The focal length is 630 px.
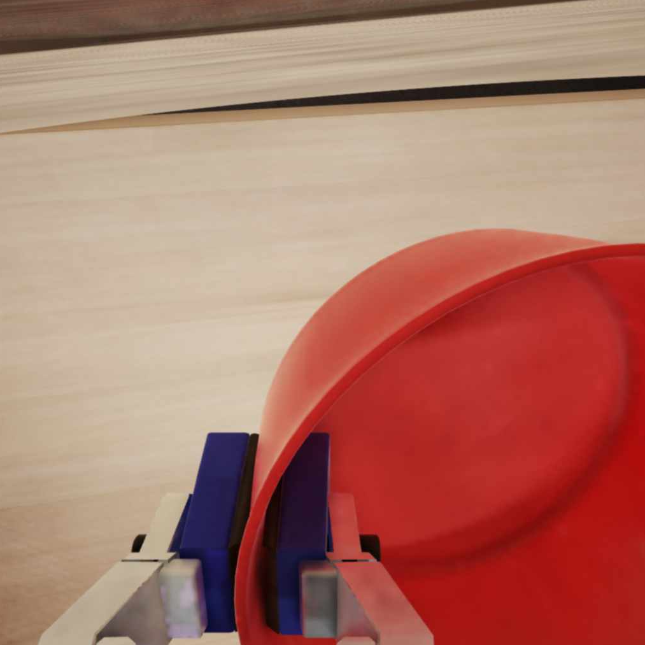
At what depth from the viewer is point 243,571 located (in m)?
0.099

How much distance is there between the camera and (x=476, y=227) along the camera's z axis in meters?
0.340

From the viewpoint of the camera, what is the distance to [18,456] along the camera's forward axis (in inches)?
13.13

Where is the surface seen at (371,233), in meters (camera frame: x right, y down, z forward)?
(0.025, -0.046, 0.328)

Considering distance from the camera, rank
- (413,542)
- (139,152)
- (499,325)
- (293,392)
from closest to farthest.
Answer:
1. (293,392)
2. (499,325)
3. (413,542)
4. (139,152)

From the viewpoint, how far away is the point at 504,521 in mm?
172

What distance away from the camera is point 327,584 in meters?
0.105

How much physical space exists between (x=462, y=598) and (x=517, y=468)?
3.7 cm

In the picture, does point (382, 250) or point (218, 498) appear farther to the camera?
point (382, 250)

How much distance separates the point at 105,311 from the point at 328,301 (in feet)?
0.697

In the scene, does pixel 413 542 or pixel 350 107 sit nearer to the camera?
pixel 413 542

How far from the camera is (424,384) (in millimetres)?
148

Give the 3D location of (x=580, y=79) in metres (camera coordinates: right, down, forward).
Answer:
(0.463, -0.436, 1.140)

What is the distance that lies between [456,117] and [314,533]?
25.5cm

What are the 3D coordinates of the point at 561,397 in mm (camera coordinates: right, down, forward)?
(60, 19, 159)

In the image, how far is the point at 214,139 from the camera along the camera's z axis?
0.957ft

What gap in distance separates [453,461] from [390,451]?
18 mm

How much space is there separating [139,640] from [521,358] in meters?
0.100

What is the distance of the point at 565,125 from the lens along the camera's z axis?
12.90 inches

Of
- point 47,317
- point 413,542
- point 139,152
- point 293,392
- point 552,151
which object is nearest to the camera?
point 293,392

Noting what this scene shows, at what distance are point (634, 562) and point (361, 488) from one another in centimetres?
6.9

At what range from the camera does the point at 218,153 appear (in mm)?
294
